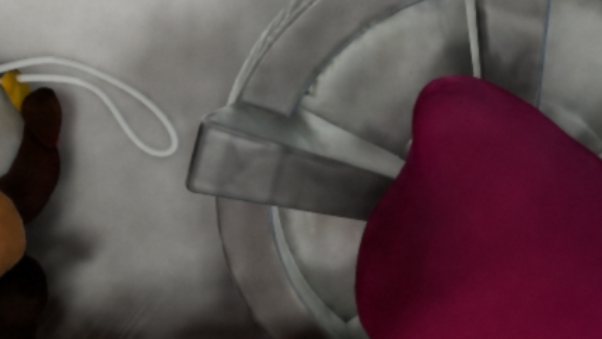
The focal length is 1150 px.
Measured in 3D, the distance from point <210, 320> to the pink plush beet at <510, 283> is ten centimetres.
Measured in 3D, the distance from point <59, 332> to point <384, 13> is twelve centimetres.
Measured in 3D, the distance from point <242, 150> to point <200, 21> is three centimetres.
